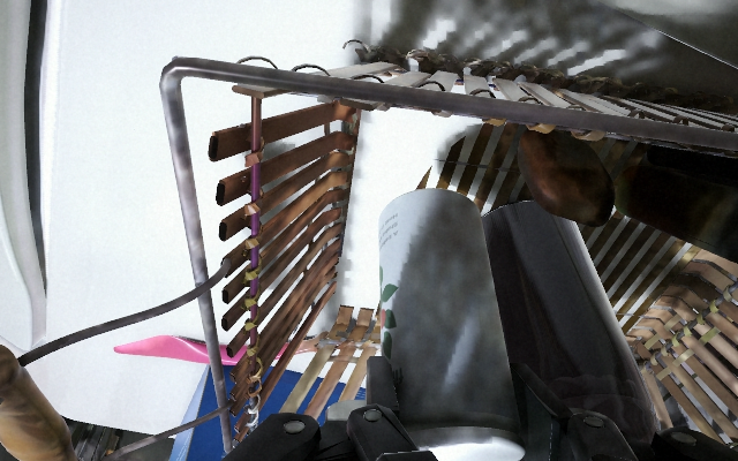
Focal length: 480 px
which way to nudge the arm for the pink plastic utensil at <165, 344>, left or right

left

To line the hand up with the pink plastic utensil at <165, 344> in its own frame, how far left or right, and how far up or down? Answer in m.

0.17 left, 0.06 down

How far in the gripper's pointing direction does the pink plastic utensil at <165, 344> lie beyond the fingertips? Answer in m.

0.20

